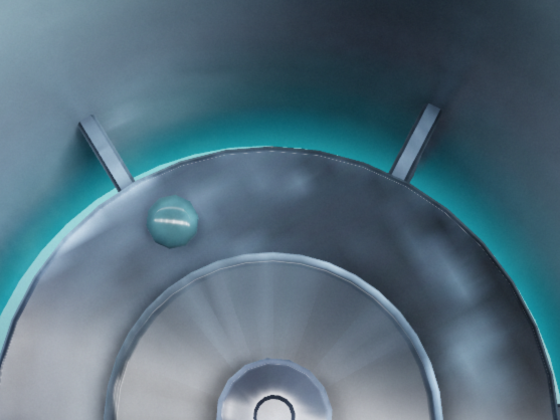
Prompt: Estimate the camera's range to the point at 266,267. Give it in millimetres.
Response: 69mm

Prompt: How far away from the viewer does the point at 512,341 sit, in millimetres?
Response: 71mm

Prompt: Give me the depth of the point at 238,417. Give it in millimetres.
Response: 64mm

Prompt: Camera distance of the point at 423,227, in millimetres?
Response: 73mm

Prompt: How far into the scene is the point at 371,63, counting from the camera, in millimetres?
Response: 74mm

